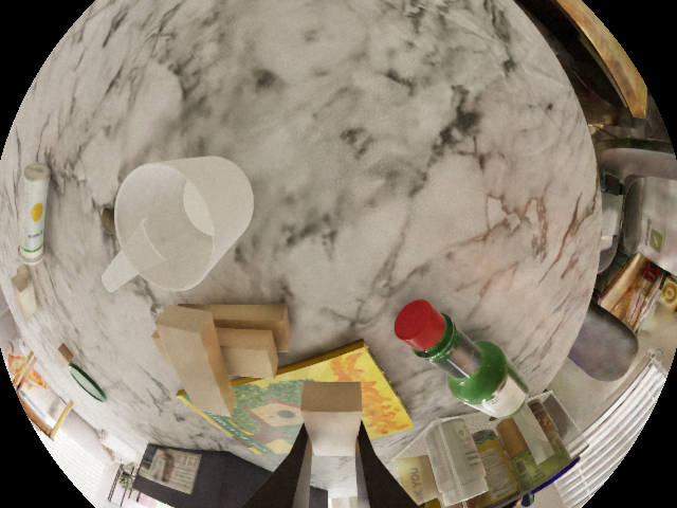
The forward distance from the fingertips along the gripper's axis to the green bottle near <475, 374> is 1.1 centimetres.
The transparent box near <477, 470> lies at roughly 13.9 centimetres from the camera.
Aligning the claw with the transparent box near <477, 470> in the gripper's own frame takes 13.6 centimetres to the right and 11.8 centimetres down.
